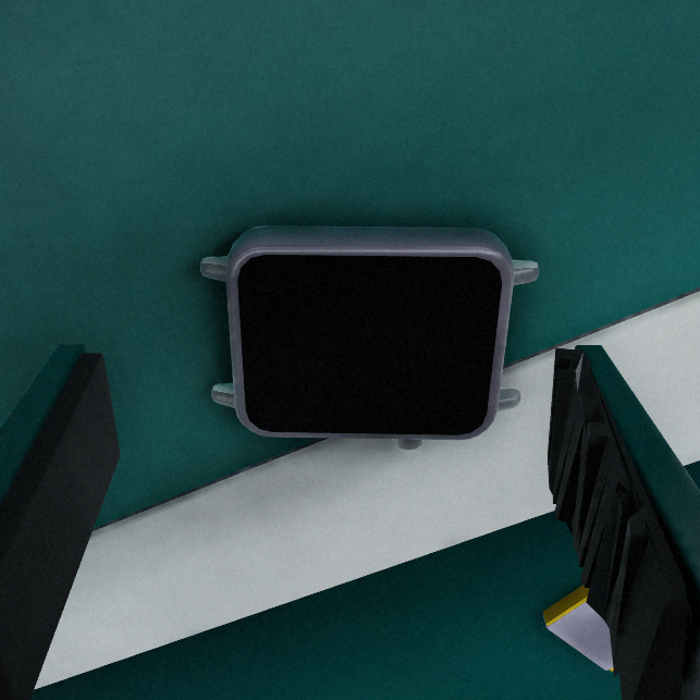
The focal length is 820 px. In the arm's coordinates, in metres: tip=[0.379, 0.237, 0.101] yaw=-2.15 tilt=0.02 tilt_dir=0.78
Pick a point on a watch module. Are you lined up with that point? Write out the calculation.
Watch module: pixel (383, 336)
Where the gripper would land: (333, 341)
Error right in the picture ≈ 0.009 m
Error up in the picture ≈ 0.001 m
Picture right, in the arm's axes = (cos(yaw), sin(yaw)) = (cos(-2.15), sin(-2.15)) = (-0.547, -0.837)
Picture up, in the arm's axes = (-sin(yaw), cos(yaw)) = (0.837, -0.547)
Move = error right · picture right + error up · picture up = 0.009 · (-0.547, -0.837) + 0.001 · (0.837, -0.547) = (-0.004, -0.008) m
Target = tip + move = (0.379, 0.237) + (-0.004, -0.008) = (0.375, 0.229) m
Length of the move = √((-0.004)² + (-0.008)²) = 0.009 m
Lined up (within 0.02 m)? 0.009 < 0.02, so yes
